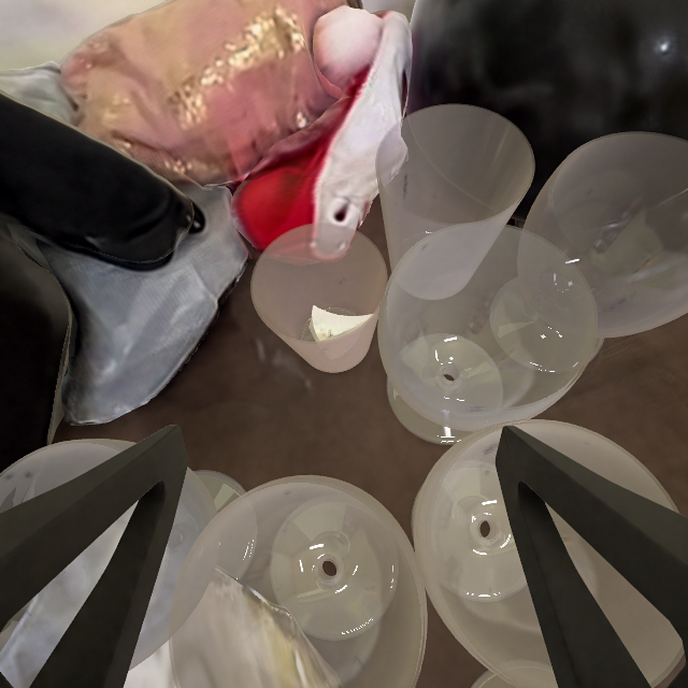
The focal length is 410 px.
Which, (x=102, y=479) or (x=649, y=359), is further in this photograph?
(x=649, y=359)

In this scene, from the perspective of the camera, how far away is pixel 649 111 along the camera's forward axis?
0.672 ft

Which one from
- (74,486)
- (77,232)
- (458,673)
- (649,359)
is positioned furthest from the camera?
(649,359)

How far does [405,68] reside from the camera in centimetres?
25.6

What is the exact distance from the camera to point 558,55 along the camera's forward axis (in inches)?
7.81

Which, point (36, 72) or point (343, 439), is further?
point (36, 72)

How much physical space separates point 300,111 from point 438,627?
0.301 meters

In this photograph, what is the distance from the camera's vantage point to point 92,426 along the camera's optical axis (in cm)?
25.2

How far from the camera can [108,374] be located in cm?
22.6

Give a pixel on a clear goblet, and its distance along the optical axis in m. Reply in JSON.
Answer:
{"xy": [447, 285], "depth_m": 0.197}

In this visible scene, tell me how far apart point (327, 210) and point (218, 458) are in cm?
15.2

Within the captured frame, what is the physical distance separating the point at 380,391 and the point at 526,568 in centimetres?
15.0

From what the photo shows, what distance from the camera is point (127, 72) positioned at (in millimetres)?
249

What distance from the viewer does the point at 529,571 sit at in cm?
9.7

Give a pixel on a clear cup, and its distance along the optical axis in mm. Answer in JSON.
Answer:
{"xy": [292, 276], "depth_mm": 224}

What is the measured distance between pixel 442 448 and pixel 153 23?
309mm

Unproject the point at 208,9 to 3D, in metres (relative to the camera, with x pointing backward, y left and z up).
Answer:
(-0.238, 0.078, 0.193)

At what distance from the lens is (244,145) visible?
0.269 m

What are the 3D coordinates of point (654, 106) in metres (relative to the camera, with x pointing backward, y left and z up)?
(-0.204, -0.154, 0.117)
